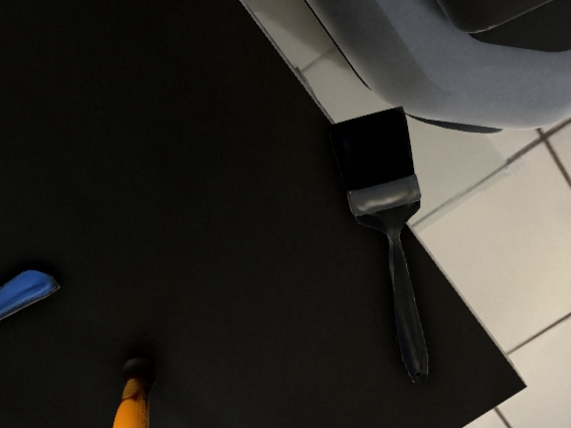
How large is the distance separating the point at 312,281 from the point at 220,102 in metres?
0.10

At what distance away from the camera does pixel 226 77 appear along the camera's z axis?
307 millimetres

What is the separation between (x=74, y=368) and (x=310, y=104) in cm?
16.9

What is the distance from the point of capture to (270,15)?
1051 millimetres

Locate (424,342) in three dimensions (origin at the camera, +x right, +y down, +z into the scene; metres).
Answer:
(0.067, 0.062, 0.356)

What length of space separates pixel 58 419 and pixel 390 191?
0.20m

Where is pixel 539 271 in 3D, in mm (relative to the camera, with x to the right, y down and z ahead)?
(425, 97, 1239)

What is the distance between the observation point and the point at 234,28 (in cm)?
30.0

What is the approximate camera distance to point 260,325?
35.1cm

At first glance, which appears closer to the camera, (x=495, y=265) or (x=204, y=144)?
(x=204, y=144)

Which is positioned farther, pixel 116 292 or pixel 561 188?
pixel 561 188

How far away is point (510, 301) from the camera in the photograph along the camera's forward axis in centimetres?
125.5

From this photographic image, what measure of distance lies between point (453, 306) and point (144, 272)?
0.486 feet

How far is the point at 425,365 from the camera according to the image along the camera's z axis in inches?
14.20

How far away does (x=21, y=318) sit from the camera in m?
0.34

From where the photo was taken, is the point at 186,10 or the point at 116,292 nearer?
the point at 186,10

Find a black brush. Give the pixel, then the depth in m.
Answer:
[360,146], 0.316 m

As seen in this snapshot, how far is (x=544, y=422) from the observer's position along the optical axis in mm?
1354
